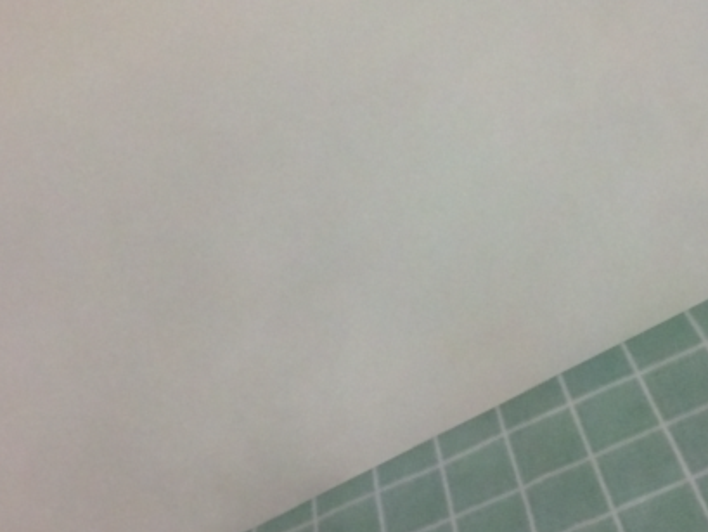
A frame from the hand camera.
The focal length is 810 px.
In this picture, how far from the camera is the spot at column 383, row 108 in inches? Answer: 16.0
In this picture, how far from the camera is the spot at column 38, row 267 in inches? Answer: 17.3
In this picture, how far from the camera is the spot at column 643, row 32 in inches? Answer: 15.6
